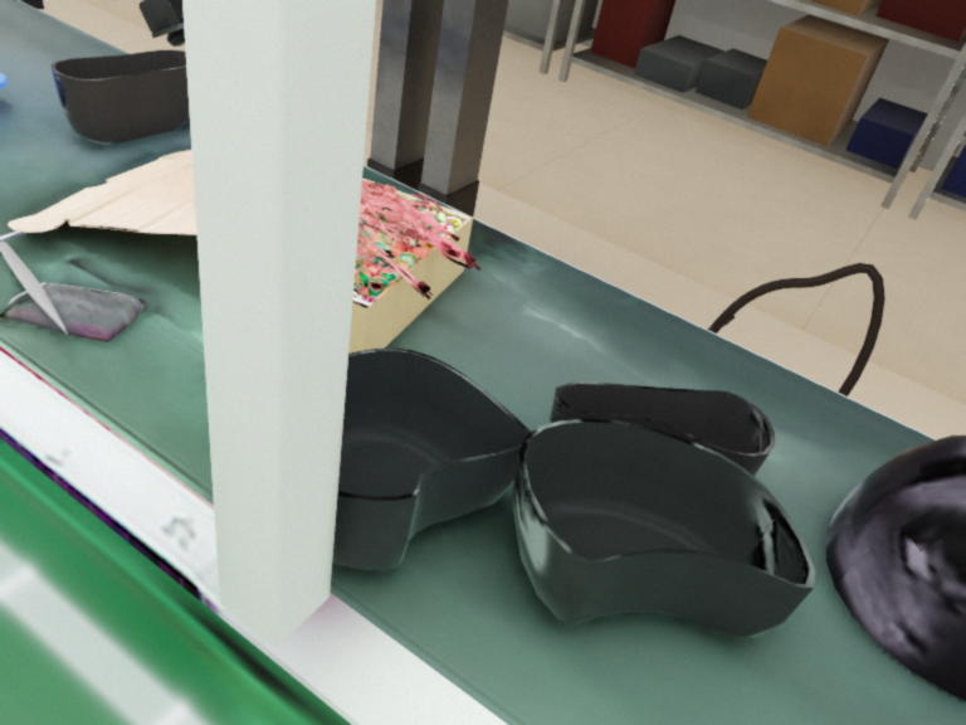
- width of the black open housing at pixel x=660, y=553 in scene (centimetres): 10.0
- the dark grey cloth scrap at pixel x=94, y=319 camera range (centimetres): 54.7
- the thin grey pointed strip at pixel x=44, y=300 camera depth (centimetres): 54.6
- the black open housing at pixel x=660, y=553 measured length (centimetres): 15.1
